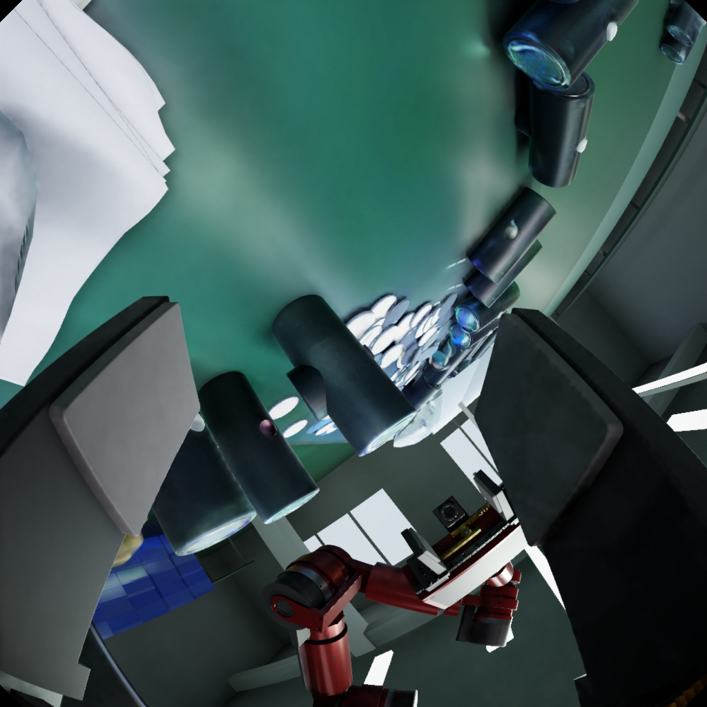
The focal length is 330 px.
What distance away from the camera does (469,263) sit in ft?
1.26

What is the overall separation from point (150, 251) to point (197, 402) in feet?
0.32

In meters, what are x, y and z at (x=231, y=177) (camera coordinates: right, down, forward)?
(-0.054, -0.077, 0.126)

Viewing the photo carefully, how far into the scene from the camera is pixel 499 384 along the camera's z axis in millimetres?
62

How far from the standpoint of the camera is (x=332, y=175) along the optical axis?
16.0 centimetres

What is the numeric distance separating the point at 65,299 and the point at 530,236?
1.260 feet

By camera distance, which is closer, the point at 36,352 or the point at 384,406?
the point at 36,352

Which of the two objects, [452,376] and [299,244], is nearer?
[299,244]

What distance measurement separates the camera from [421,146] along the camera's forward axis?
0.586 ft

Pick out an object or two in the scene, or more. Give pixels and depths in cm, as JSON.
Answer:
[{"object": "white sheet", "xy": [103, 101], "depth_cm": 6.1}, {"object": "dark cylinder", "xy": [565, 127], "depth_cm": 16.2}]

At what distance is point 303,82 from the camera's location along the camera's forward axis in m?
0.11

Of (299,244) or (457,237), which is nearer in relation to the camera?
(299,244)

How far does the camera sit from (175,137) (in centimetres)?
9.5

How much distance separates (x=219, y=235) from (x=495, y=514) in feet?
1.06

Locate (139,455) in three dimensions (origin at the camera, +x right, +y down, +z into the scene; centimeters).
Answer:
(-3.5, 1.7, 4.5)

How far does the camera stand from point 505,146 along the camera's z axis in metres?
0.23

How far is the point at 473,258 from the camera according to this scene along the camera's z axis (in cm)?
34.3

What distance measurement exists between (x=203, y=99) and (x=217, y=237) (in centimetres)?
7.0
